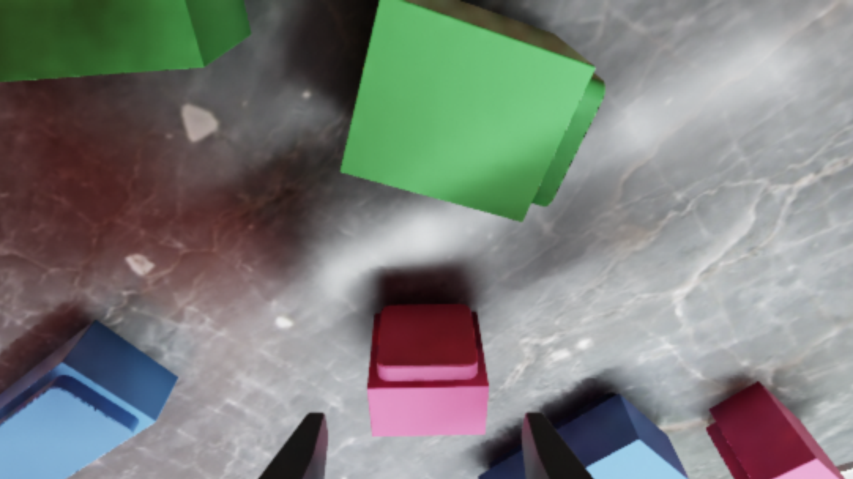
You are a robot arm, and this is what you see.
Q1. What's the straight-line gap from fingertip to the blue long toy brick at (101, 415)?
A1. roughly 3.7 in

Q2. What is the distance that the fingertips are from the pink toy brick at (448, 382)?
A2. roughly 0.5 in

Q3. What is the projected distance from the fingertips to the surface at (188, 174) along the approach direction?
A3. roughly 1.5 in

Q4. Forward distance along the gripper's axis, fingertips to the surface at (164, 265)?
A4. roughly 1.4 in

Q5. Is the surface at (164, 265) on the left or right of the gripper as seen in the photo?
A5. left

Q6. The surface at (82, 92) closer than 2 in to the fingertips?
A6. no

